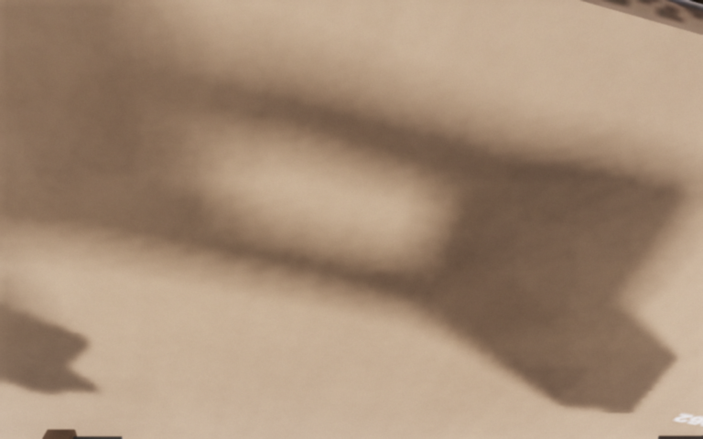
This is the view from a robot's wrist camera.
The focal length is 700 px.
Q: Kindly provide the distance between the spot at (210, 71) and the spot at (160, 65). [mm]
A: 5 mm
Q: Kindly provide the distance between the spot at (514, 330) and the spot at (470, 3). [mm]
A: 58 mm
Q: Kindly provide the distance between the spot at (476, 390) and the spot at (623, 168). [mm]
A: 54 mm
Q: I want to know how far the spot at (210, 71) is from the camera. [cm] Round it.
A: 8 cm
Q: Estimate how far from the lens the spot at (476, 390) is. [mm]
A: 125 mm
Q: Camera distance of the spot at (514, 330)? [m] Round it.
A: 0.11 m
